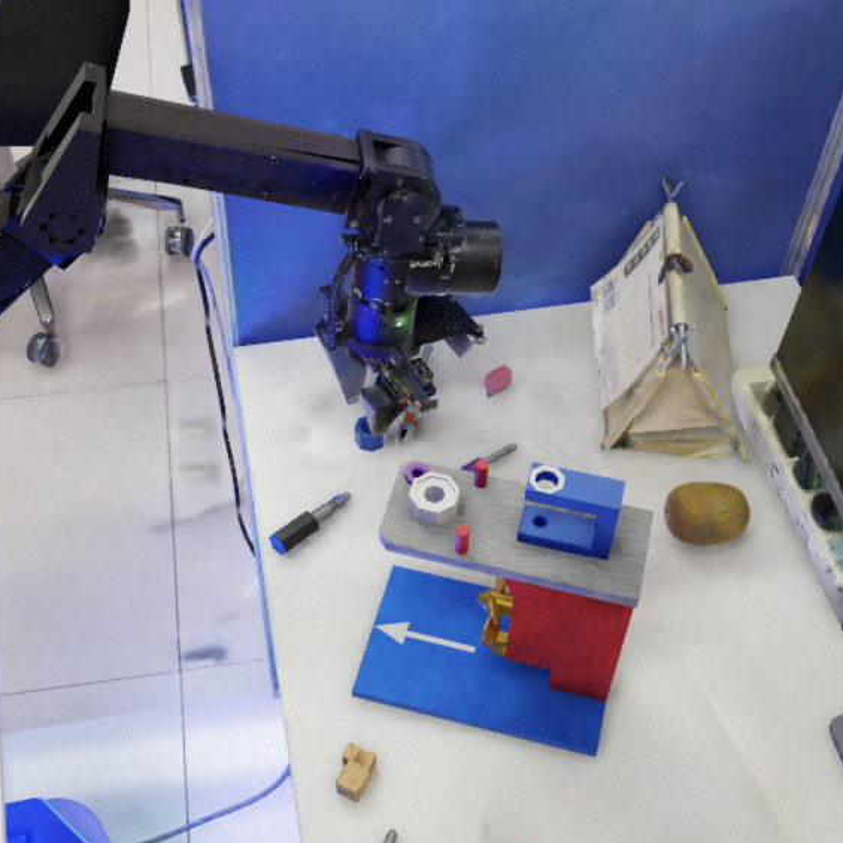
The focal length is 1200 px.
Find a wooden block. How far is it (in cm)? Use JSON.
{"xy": [348, 788], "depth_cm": 89.0}
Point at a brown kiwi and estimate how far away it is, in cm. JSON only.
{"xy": [722, 505], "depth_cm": 101.8}
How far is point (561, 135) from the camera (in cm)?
108.6
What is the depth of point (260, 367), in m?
1.190
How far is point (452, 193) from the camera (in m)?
1.114
